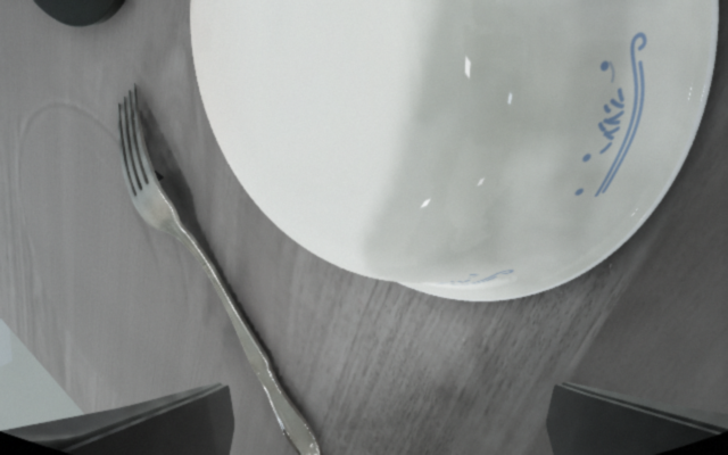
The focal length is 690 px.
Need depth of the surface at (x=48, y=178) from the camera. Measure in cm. 38.3 cm
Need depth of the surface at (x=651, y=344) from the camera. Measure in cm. 18.2 cm
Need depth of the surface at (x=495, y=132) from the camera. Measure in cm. 14.2 cm
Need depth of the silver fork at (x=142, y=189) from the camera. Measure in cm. 29.2 cm
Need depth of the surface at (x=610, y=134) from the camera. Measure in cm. 15.0 cm
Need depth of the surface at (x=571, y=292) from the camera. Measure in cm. 19.3 cm
